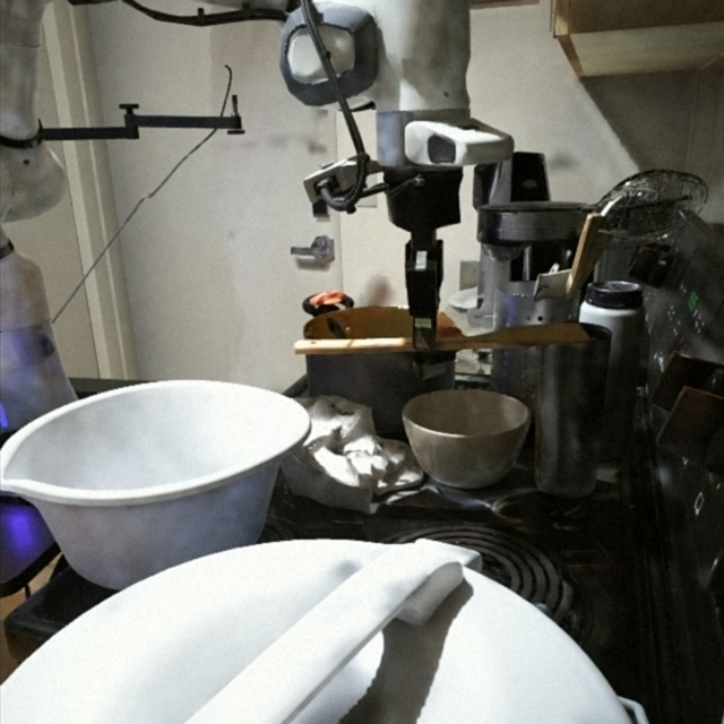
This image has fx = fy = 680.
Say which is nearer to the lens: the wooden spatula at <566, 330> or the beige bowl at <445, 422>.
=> Pretty sure it's the wooden spatula.
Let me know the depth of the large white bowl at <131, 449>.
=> Roughly 30 inches.
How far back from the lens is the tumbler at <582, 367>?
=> Around 29 inches.
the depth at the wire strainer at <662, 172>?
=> It's 32 inches away.
